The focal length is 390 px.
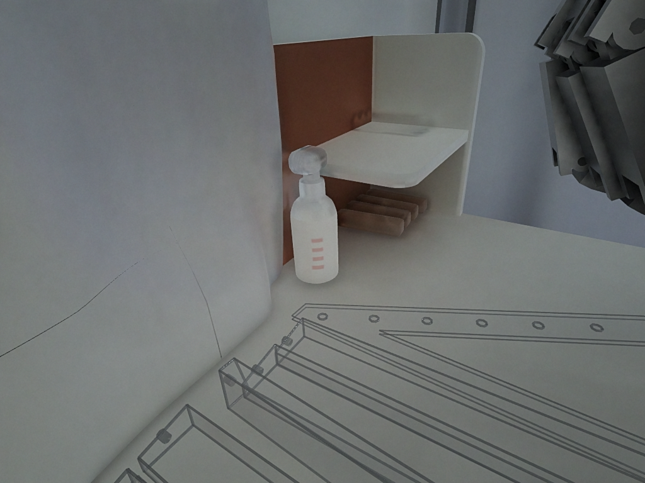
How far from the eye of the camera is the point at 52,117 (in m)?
0.166

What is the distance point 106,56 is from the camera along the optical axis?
193mm

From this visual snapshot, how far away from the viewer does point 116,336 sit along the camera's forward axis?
206mm

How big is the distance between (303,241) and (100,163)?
171mm

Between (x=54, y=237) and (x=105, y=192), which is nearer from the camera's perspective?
(x=54, y=237)

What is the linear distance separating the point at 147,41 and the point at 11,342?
0.525 ft

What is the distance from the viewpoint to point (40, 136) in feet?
0.528

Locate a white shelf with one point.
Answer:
(398, 161)

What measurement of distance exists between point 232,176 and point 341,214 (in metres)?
0.187

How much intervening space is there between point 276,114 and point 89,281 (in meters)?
0.188

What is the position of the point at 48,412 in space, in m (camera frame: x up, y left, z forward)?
(-0.079, 0.126, 0.180)

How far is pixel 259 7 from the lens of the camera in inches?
10.78

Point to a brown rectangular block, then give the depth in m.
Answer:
[379,224], 0.428 m

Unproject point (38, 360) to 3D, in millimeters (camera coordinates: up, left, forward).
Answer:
(-53, 126, 173)

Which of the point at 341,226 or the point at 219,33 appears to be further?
the point at 341,226

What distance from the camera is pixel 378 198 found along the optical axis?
1.581 ft

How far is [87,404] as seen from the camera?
196 millimetres

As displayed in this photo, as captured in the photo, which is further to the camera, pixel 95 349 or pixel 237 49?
pixel 237 49

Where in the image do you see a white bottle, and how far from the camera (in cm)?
[322,246], 33.5 cm

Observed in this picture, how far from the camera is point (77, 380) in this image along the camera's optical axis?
19.0 cm
